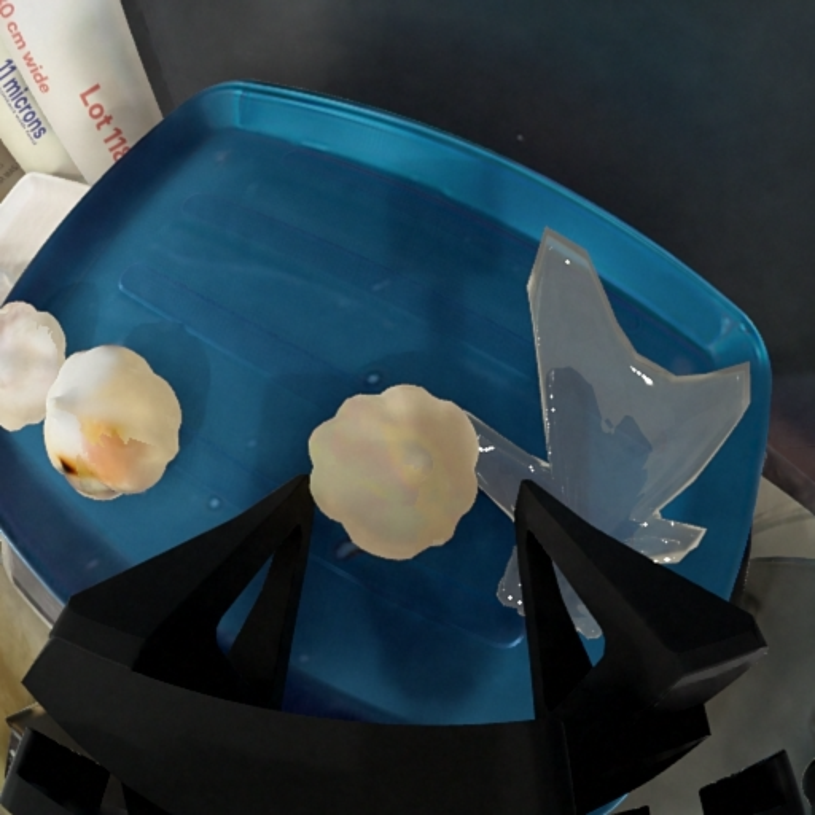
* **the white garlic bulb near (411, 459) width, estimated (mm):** 41
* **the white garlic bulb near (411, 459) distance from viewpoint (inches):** 3
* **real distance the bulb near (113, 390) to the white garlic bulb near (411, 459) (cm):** 8
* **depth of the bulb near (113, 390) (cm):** 9
